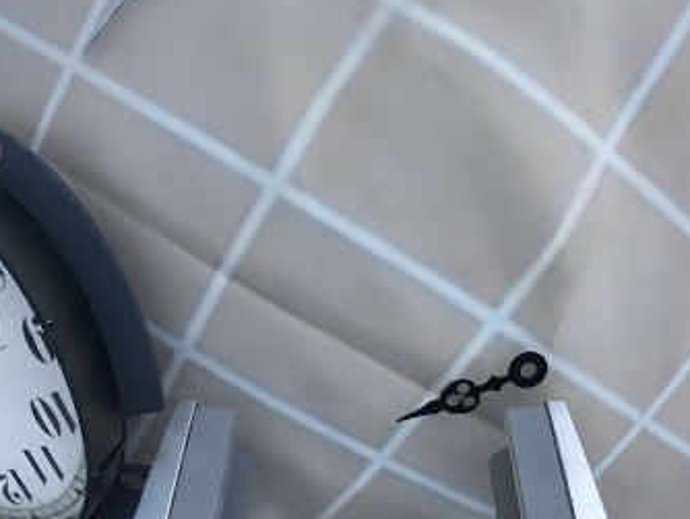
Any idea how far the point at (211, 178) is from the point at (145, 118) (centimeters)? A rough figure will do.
~2 centimeters

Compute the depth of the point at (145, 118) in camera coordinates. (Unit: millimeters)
Looks like 104 millimeters.

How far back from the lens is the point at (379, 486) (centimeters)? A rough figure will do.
Estimated at 12 centimeters.

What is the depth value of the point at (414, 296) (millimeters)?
111 millimeters, roughly.

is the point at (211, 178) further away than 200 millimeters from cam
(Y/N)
N.

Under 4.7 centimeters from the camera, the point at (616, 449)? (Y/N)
N.

